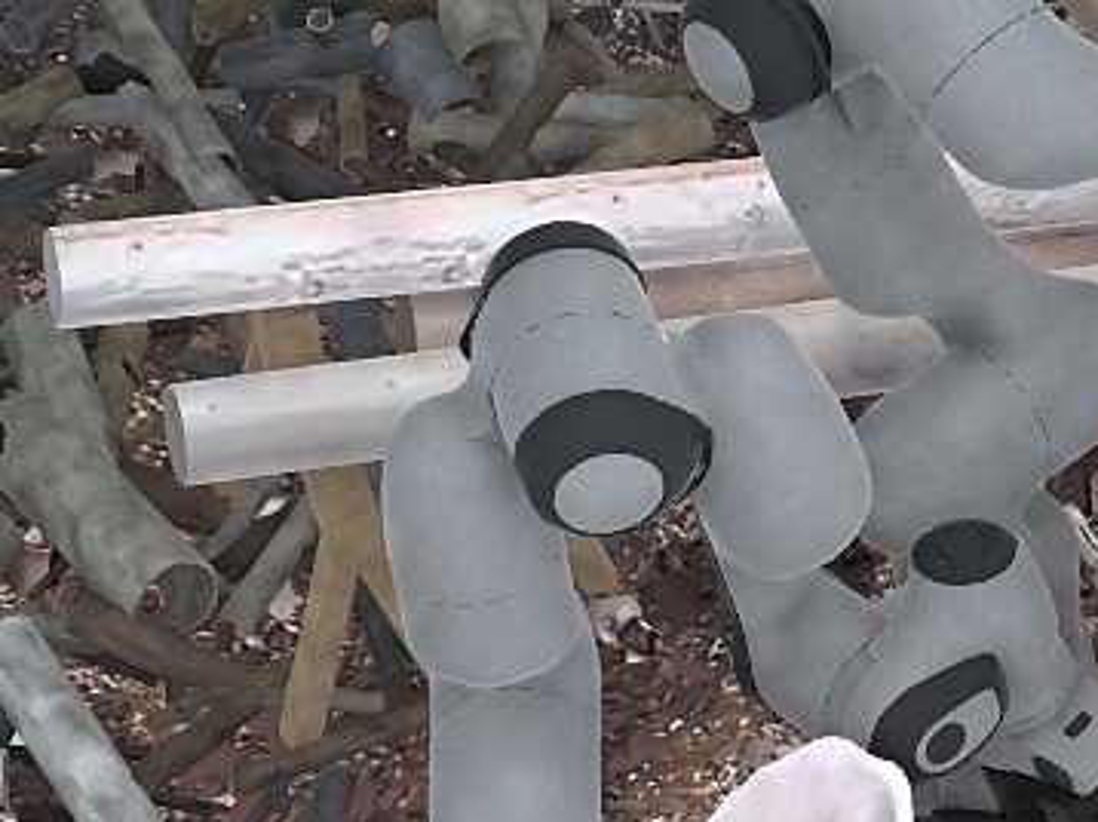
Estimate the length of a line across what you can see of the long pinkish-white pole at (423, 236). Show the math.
Real span ≈ 7.4 cm
Edge pixels: (419, 190), (429, 291)
Span in the image = √((429 − 419)² + (291 − 190)²) = 101 px
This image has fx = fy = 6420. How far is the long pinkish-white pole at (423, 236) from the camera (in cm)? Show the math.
Distance from the camera = focal length × real span / span in the image = 6420 × 7.4 / 101 = 470.4 cm
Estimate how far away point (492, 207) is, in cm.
472.1
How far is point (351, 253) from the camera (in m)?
4.687
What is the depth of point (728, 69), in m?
4.125
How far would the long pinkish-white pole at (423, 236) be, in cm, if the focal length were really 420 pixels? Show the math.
Distance from the camera = focal length × real span / span in the image = 420 × 7.4 / 101 = 30.8 cm
